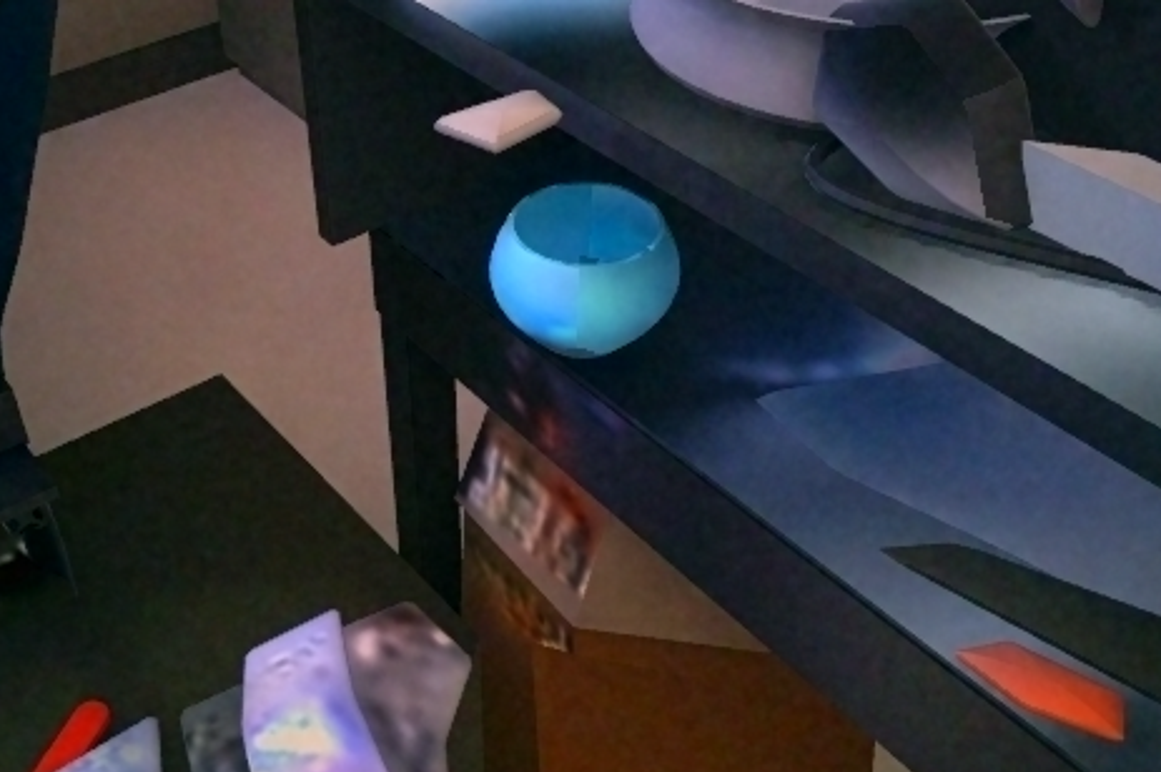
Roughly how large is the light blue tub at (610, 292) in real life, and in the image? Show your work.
True span ≈ 10.3 cm
Edge pixels: (501, 307), (666, 225)
Apparent span = sqrt((666 - 501)^2 + (307 - 225)^2) = 184 px
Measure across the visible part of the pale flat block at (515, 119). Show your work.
True span ≈ 4.6 cm
Edge pixels: (456, 139), (556, 106)
Apparent span = sqrt((556 - 456)^2 + (139 - 106)^2) = 105 px
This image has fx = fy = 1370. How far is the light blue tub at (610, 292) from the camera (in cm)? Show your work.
Distance = focal length * true span / apparent span = 1370 * 10.3 / 184 = 76.7 cm
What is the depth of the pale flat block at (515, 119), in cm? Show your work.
Distance = focal length * true span / apparent span = 1370 * 4.6 / 105 = 60.0 cm
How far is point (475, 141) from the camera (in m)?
0.566
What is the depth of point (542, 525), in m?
0.921
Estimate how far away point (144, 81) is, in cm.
263.9
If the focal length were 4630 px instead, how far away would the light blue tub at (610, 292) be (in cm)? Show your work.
Distance = focal length * true span / apparent span = 4630 * 10.3 / 184 = 259.2 cm
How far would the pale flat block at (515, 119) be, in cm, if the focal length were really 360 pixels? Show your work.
Distance = focal length * true span / apparent span = 360 * 4.6 / 105 = 15.8 cm
